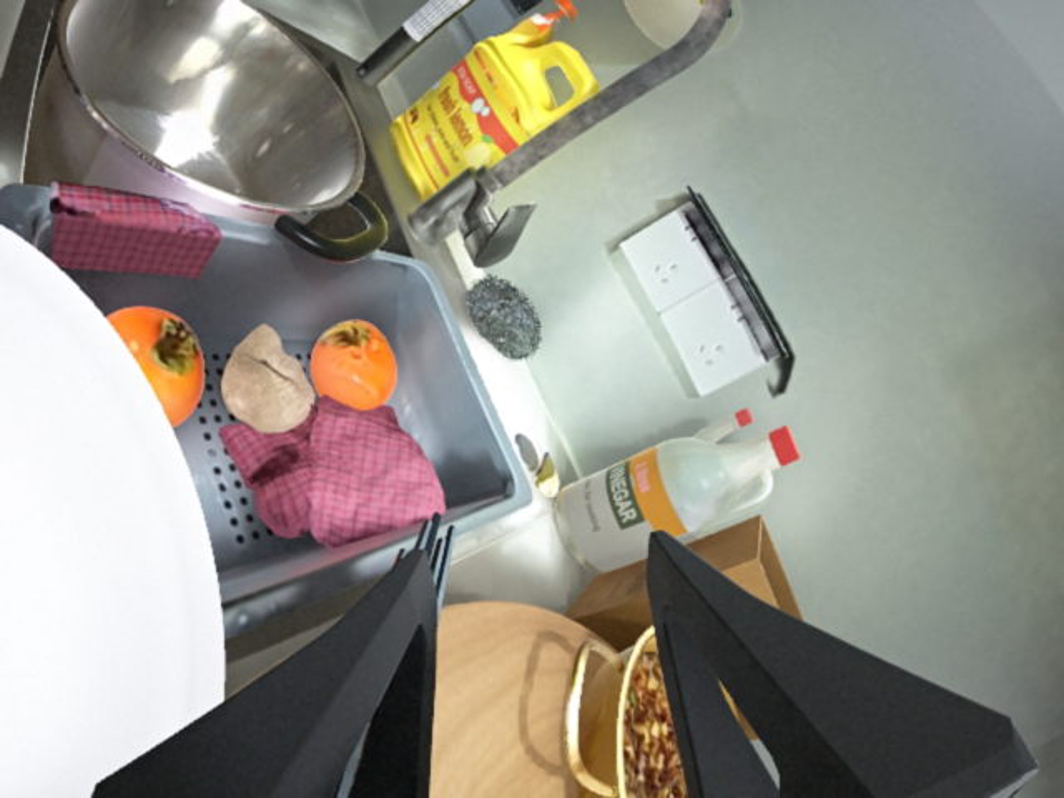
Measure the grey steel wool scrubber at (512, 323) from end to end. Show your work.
Actual span ≈ 9.2 cm
Opposite edges: (471, 287), (540, 347)
Apparent span = √((540 - 471)² + (347 - 287)²) = 91 px
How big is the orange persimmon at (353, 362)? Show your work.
Actual span ≈ 7.4 cm
Opposite edges: (312, 349), (397, 377)
Apparent span = √((397 - 312)² + (377 - 349)²) = 89 px
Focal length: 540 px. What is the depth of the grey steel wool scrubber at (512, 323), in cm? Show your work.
Distance from the camera = focal length × actual span / apparent span = 540 × 9.2 / 91 = 54.6 cm
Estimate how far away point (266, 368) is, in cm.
36.5
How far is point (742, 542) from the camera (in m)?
0.381
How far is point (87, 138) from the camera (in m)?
0.222
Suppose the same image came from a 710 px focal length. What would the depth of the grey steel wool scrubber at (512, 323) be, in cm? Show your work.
Distance from the camera = focal length × actual span / apparent span = 710 × 9.2 / 91 = 71.8 cm
